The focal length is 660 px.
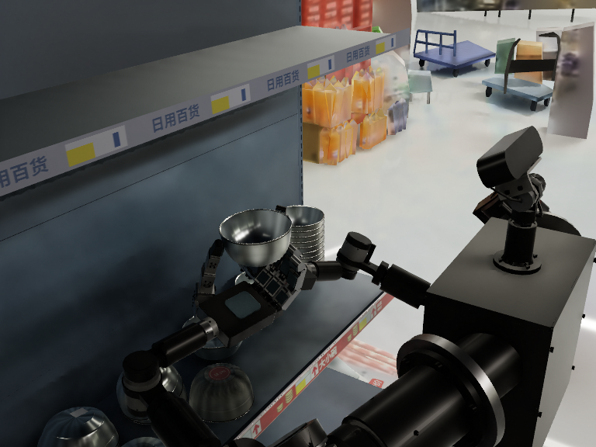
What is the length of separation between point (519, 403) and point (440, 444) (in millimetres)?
172

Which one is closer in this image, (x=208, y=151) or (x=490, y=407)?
(x=490, y=407)

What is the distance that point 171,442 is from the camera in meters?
1.067

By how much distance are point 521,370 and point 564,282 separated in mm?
148

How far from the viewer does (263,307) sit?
1321 mm

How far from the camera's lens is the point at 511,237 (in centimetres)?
94.4

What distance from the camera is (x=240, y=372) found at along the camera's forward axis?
1.424 metres

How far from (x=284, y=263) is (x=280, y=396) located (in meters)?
0.316

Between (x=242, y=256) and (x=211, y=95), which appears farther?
(x=242, y=256)

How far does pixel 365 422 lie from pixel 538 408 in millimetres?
268

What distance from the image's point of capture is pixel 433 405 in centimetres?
78.4

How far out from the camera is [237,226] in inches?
52.38

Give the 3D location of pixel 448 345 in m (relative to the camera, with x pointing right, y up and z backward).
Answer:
(0.184, -0.150, -0.811)

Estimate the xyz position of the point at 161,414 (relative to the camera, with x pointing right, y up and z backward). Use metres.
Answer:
(-0.226, -0.318, -1.098)

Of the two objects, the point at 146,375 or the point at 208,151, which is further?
the point at 208,151

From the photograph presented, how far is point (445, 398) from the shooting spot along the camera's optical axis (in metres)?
0.793

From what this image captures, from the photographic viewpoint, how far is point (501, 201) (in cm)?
134.7
